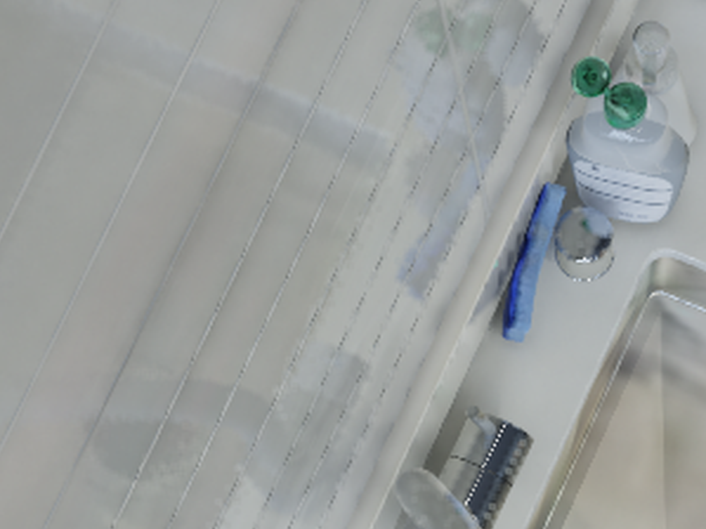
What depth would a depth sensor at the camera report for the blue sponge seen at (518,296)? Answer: about 1.74 metres
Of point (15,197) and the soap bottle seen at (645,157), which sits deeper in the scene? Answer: the soap bottle seen at (645,157)
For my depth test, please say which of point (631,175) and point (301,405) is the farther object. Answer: point (631,175)
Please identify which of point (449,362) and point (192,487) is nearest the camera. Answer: point (192,487)
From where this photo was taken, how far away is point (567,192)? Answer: about 1.83 metres
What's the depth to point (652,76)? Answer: about 1.65 metres
